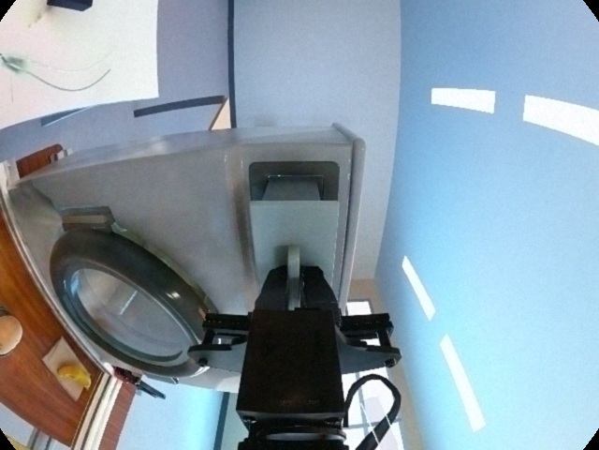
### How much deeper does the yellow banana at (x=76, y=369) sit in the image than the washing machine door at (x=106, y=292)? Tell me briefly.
Something like 43 millimetres.

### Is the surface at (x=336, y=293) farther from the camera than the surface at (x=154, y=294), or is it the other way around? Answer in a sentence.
The more distant is the surface at (x=336, y=293).

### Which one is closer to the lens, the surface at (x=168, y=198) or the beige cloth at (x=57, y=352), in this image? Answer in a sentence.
The nearer one is the surface at (x=168, y=198).

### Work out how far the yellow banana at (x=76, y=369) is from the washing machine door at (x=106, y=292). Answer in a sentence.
It comes to 260 millimetres.

